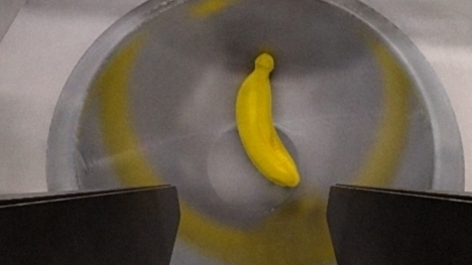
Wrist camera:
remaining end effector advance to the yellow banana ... 8 cm.
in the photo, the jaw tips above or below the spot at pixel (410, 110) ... Below.
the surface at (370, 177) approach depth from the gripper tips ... 5 cm.
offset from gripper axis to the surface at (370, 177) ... Right 5 cm and down 4 cm.
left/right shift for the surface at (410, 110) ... Right 7 cm.
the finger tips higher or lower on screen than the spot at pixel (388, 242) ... Higher.
